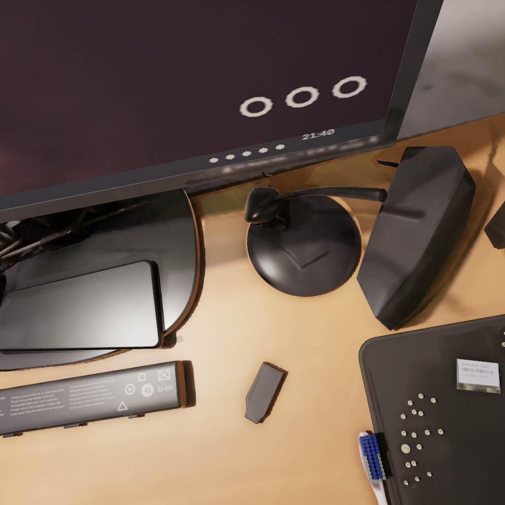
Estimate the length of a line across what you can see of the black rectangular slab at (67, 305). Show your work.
Real span ~ 15.4 cm
Edges: (2, 307), (160, 304)
Apparent span = sqrt((160 - 2)**2 + (307 - 304)**2) = 158 px
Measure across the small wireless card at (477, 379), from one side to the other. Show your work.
Real span ~ 2.3 cm
Edges: (476, 391), (479, 361)
Apparent span = sqrt((479 - 476)**2 + (391 - 361)**2) = 30 px
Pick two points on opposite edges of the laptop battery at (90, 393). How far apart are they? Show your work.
Real span ~ 3.8 cm
Edges: (87, 374), (95, 421)
Apparent span = sqrt((95 - 87)**2 + (421 - 374)**2) = 48 px
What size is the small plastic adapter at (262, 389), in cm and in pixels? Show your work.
Real span ~ 4.7 cm
Edges: (248, 419), (274, 366)
Apparent span = sqrt((274 - 248)**2 + (419 - 366)**2) = 59 px
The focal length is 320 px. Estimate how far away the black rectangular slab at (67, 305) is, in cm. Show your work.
Distance from the camera = focal length * real span / apparent span = 320 * 15.4 / 158 = 31.2 cm
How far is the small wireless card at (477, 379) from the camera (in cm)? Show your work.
Distance from the camera = focal length * real span / apparent span = 320 * 2.3 / 30 = 24.5 cm
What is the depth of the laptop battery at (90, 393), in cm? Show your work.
Distance from the camera = focal length * real span / apparent span = 320 * 3.8 / 48 = 25.3 cm
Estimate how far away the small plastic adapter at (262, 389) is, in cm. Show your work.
Distance from the camera = focal length * real span / apparent span = 320 * 4.7 / 59 = 25.5 cm
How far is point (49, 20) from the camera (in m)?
0.139
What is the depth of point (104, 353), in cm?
29.2
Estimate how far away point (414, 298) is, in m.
0.251
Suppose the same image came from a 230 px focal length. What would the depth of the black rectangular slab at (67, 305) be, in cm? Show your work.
Distance from the camera = focal length * real span / apparent span = 230 * 15.4 / 158 = 22.4 cm
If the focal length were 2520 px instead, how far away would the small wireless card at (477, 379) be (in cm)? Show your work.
Distance from the camera = focal length * real span / apparent span = 2520 * 2.3 / 30 = 193.2 cm
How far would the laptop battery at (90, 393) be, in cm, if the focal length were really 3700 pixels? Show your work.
Distance from the camera = focal length * real span / apparent span = 3700 * 3.8 / 48 = 292.9 cm
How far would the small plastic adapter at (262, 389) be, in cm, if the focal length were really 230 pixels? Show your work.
Distance from the camera = focal length * real span / apparent span = 230 * 4.7 / 59 = 18.3 cm
